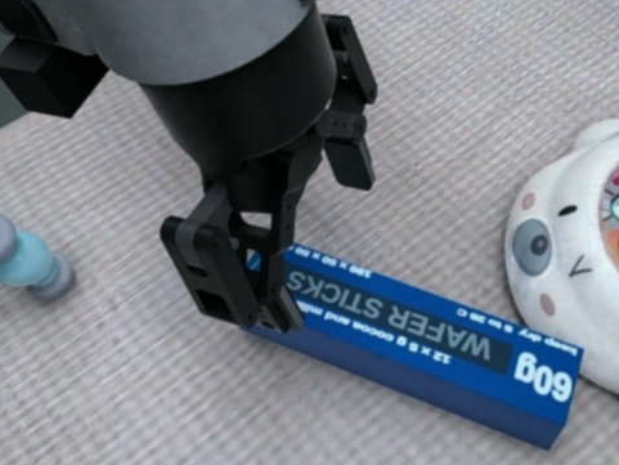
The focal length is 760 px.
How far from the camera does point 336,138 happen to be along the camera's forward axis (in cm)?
39.6

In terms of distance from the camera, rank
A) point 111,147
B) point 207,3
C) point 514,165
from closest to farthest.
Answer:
point 207,3 → point 514,165 → point 111,147

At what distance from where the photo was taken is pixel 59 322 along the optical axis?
1.711ft

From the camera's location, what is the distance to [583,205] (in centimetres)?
47.8

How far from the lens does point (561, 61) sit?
0.61m

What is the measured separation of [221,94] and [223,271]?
74 mm

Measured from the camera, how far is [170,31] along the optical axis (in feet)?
0.78

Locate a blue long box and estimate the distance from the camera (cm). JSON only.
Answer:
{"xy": [445, 363], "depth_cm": 42.8}

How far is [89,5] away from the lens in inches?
9.35

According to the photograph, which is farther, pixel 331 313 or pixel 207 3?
pixel 331 313

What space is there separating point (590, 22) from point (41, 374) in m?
0.50

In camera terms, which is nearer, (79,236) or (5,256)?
(5,256)

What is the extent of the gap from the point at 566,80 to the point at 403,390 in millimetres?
292

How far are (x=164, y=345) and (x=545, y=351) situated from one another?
0.797 feet

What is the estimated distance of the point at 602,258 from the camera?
457 mm

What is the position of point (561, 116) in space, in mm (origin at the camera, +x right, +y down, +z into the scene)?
(194, -89, 577)

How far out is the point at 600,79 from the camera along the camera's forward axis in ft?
1.95

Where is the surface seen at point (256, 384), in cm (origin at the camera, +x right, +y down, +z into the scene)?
(-3.3, 9.7, 48.6)
